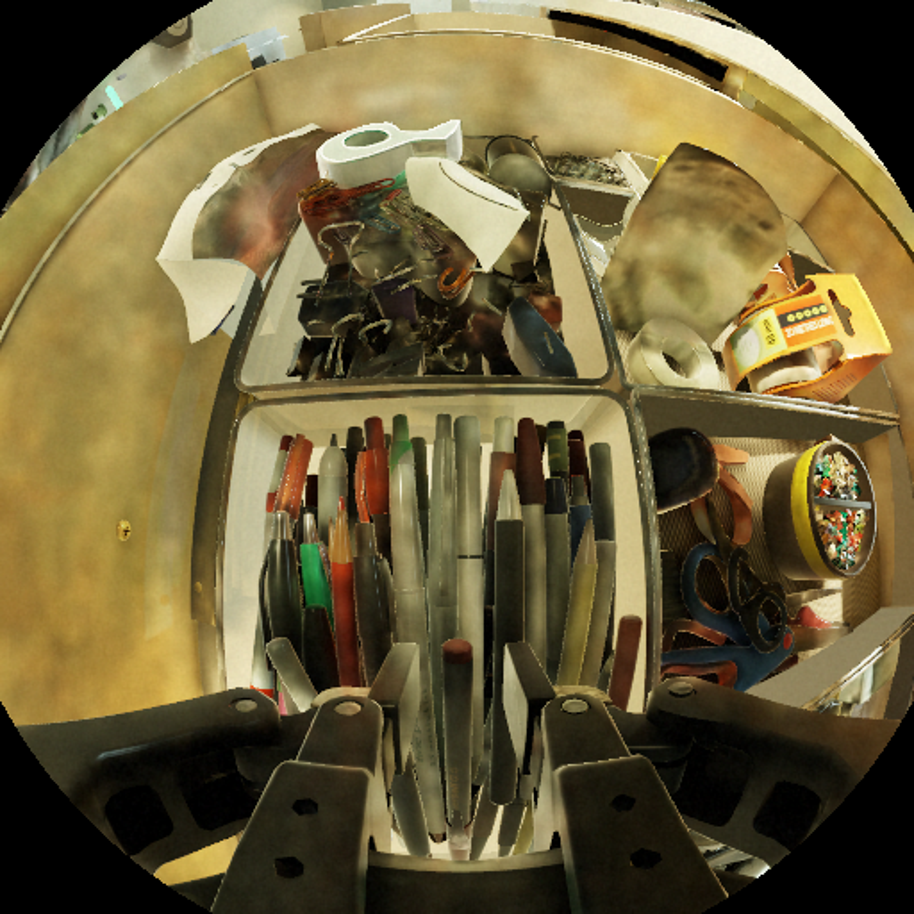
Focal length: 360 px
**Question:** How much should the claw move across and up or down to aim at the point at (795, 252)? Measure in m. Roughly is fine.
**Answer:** 0.28m right, 0.24m up.

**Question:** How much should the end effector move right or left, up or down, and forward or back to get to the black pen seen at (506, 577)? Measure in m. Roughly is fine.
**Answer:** 0.01m right, 0.03m up, 0.01m forward.

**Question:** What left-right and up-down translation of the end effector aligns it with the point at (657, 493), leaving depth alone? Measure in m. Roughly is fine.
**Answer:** 0.08m right, 0.05m up.

